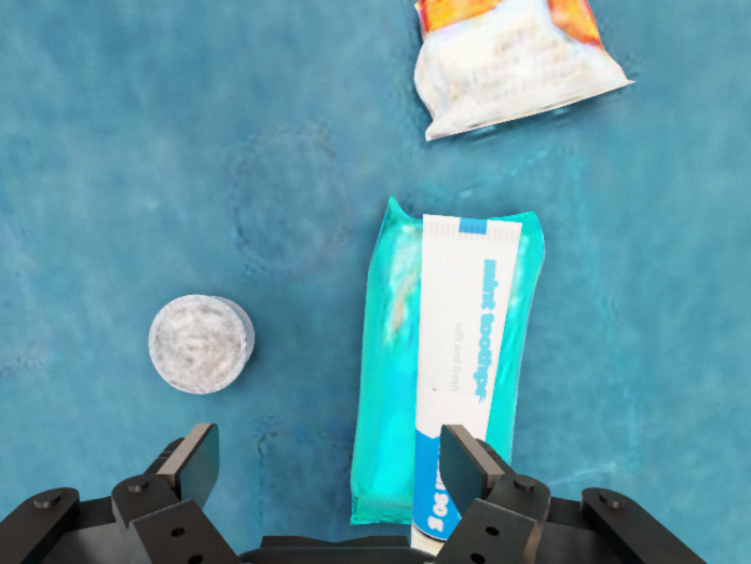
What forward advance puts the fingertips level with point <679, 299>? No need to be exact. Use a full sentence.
The approach depth from the fingertips to point <679, 299> is about 11 cm.
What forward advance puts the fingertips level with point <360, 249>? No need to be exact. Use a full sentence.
The approach depth from the fingertips to point <360, 249> is about 12 cm.
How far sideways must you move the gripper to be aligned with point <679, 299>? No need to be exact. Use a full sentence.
Seen from the wrist camera, point <679, 299> is offset from the fingertips by 23 cm to the right.
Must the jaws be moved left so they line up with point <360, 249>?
No.
